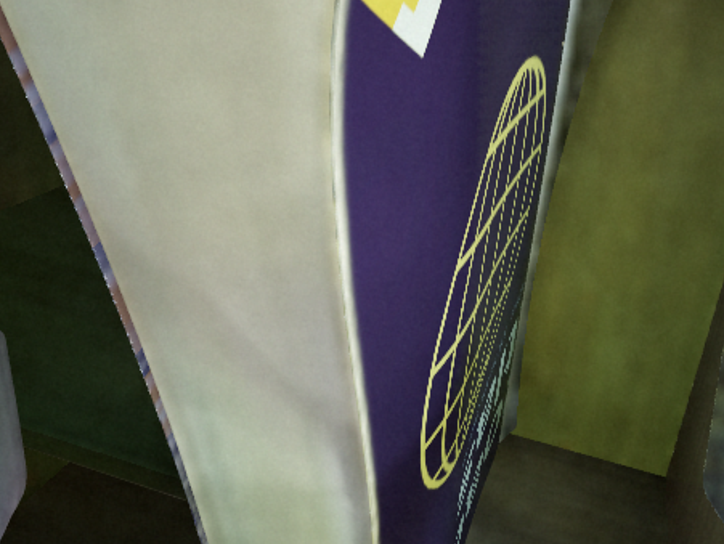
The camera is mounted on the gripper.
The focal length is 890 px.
I need to know which of point (x=440, y=357) and point (x=668, y=125) is farther from the camera.
[A] point (x=668, y=125)
[B] point (x=440, y=357)
Answer:
A
Quick one: point (x=63, y=225) nearer the lens than point (x=177, y=382)?
[A] Yes
[B] No
Answer:
B
Estimate depth: point (x=406, y=87).
[A] 7.0 cm
[B] 5.0 cm
[C] 9.9 cm
[D] 3.5 cm
Answer:
A
Using depth, how far is point (x=406, y=87) from point (x=668, y=125)?
[A] 30.6 cm
[B] 58.9 cm
Answer:
A
the depth at point (x=374, y=125)?
[A] 16.5 cm
[B] 10.6 cm
[C] 6.8 cm
Answer:
C
I want to know how far point (x=281, y=350) is from the camera.
[A] 8.6 cm
[B] 12.3 cm
Answer:
A
I want to know how far point (x=374, y=125) is from point (x=177, y=382).
[A] 8.8 cm
[B] 17.5 cm
[C] 4.4 cm
[D] 35.0 cm
Answer:
C
